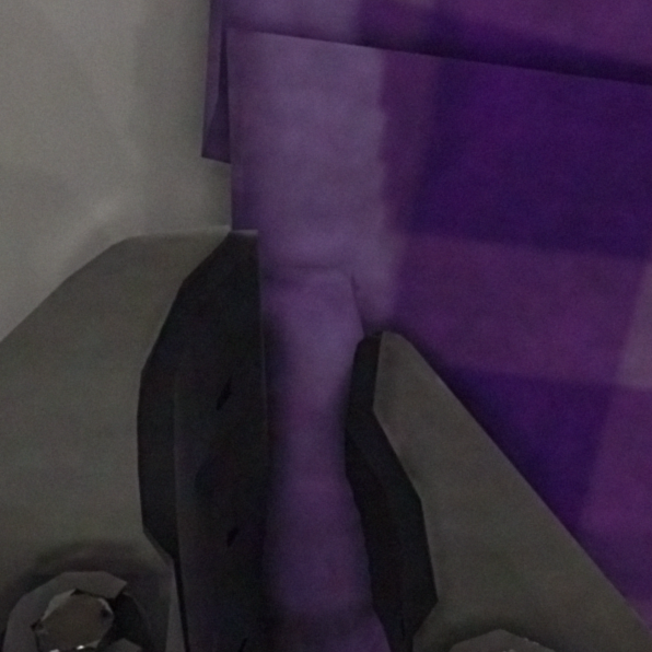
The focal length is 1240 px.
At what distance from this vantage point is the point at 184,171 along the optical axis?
0.14 metres

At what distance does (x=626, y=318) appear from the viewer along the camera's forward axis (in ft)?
0.43

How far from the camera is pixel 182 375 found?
0.295ft

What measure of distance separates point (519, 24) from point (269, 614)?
6.5 cm

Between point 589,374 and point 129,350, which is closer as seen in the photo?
point 129,350

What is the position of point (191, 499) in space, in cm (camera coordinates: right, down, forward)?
(-1.1, 1.4, 9.9)

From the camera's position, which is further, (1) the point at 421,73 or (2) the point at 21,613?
(1) the point at 421,73

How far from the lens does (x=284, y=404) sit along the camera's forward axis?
11.8 cm

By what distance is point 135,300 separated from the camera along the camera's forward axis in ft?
0.30

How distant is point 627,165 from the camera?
126 millimetres

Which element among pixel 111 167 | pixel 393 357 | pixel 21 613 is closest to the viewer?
pixel 21 613

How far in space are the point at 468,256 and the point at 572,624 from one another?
43 mm

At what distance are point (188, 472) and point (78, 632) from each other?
21 millimetres

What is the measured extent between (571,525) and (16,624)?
0.257ft

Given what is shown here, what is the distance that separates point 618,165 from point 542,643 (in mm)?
52

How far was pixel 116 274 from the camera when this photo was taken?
9.5cm

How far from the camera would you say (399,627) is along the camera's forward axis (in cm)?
11.1

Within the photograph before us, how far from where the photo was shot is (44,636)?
77mm

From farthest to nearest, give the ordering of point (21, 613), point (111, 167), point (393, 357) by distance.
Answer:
1. point (111, 167)
2. point (393, 357)
3. point (21, 613)

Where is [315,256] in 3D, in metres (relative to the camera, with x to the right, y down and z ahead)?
(-0.001, -0.007, 0.126)

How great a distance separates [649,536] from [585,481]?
0.01m

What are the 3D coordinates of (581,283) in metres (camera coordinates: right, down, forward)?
(0.027, -0.004, 0.130)

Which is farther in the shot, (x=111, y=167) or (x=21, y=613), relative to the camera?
(x=111, y=167)
